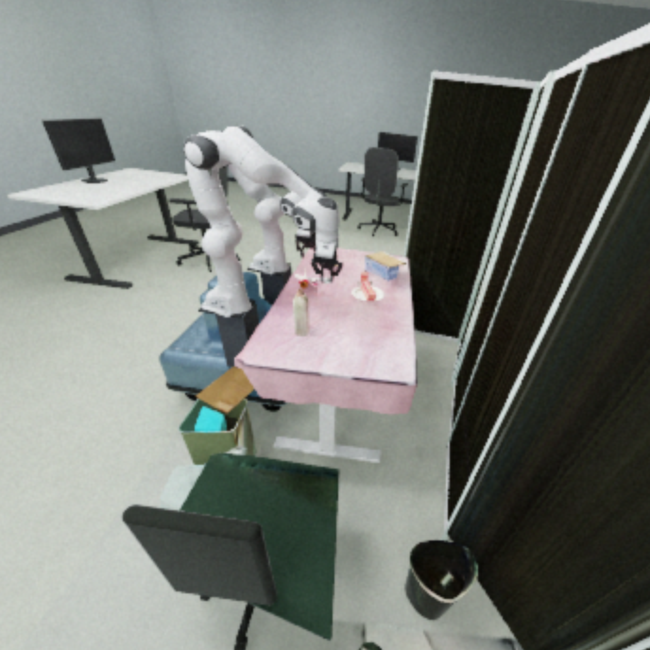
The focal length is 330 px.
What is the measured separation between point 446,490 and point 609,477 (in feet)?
3.387

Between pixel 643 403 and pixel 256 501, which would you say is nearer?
pixel 643 403

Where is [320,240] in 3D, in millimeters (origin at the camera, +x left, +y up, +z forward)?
(-1, 299, 1300)

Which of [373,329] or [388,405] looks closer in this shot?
[388,405]

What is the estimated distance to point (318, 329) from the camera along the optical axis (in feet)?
5.103

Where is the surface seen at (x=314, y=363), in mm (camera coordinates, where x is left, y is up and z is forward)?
(26, -169, 1345)

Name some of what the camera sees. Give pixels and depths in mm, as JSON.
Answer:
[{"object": "office chair", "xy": [273, 530], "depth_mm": 1076}, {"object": "black waste bin", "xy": [450, 562], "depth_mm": 1149}]

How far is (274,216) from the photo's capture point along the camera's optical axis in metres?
1.877

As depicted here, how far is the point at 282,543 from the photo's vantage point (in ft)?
3.404

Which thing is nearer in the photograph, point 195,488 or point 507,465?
point 507,465

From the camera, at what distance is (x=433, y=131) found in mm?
2123

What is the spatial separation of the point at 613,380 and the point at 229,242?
1.370 meters

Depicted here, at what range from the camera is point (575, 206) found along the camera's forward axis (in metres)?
0.770

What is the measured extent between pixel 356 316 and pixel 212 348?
888mm

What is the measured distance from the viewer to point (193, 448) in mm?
1556

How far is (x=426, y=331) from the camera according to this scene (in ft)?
9.186

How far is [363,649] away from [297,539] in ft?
1.578

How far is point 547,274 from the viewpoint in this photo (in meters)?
0.857
